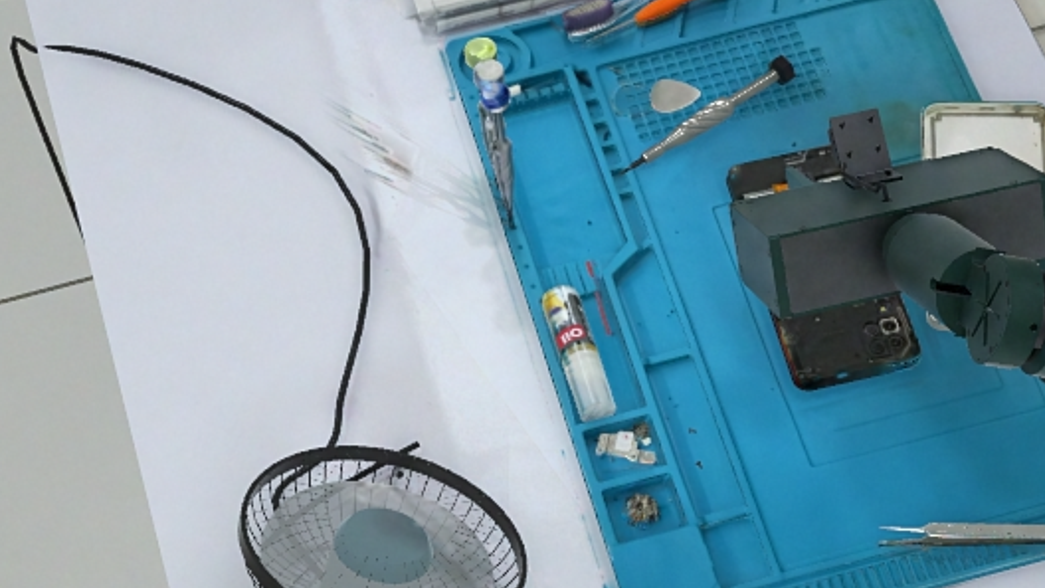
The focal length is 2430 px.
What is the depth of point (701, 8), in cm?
153.1
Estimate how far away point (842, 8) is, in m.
1.526
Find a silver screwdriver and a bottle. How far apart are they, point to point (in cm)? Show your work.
Silver screwdriver: at (693, 125), depth ~ 146.8 cm
Bottle: at (584, 377), depth ~ 136.2 cm
Gap in the image plane ~ 17.0 cm
Depth gap = 146.8 - 136.2 = 10.6 cm
Straight-line distance = sqrt(gap in the image plane**2 + depth gap**2) = sqrt(17.0**2 + 10.6**2) = 20.0 cm
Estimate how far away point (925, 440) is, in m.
1.358
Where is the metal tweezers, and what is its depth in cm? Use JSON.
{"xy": [956, 533], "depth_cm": 130.9}
